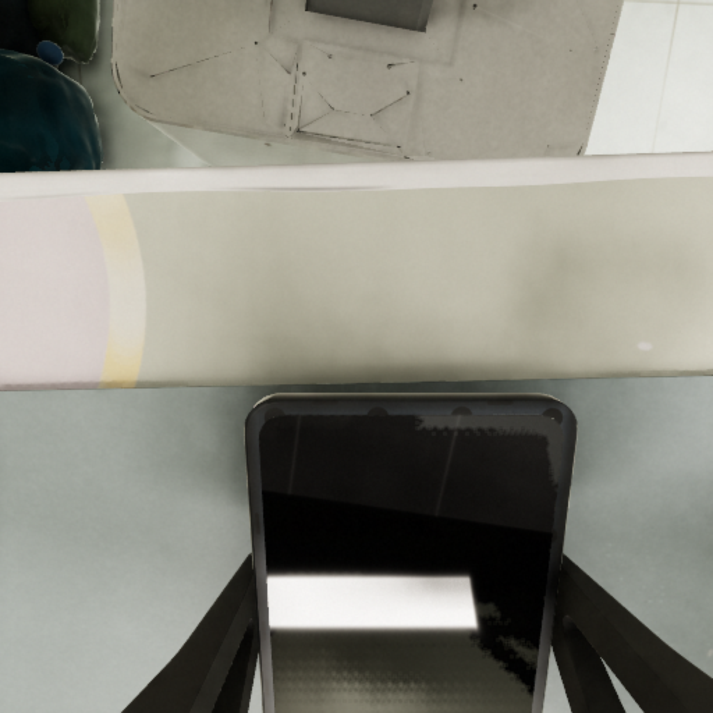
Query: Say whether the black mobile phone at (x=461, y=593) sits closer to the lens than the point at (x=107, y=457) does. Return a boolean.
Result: true
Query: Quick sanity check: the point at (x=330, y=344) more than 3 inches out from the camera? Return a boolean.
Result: true
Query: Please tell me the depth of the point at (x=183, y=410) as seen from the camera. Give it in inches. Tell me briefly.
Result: About 4.7 inches.
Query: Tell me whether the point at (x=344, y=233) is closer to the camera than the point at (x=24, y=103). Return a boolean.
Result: true
